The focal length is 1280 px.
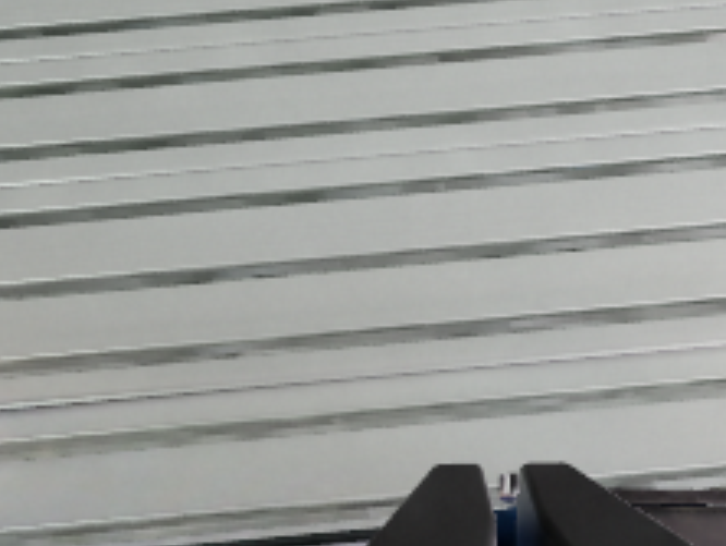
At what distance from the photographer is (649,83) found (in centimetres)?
61.7

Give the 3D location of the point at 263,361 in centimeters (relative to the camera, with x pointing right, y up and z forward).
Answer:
(-4.1, -3.7, 53.2)

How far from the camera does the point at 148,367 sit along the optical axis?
53.3 centimetres

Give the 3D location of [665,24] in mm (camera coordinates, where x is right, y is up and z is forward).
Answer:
(148, 121, 641)

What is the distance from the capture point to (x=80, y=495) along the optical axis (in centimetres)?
49.8

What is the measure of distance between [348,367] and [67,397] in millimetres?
115

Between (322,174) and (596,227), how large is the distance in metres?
0.126

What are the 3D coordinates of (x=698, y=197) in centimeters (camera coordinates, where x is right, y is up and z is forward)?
(14.9, 3.3, 57.4)

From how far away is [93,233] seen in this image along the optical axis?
577 millimetres

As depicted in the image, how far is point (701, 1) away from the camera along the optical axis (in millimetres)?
650

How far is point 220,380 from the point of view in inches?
20.75

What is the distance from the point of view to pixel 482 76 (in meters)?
0.625

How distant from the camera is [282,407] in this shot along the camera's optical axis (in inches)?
20.40

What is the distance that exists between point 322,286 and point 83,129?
14.8cm

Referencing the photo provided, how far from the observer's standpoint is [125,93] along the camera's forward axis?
62.9 cm
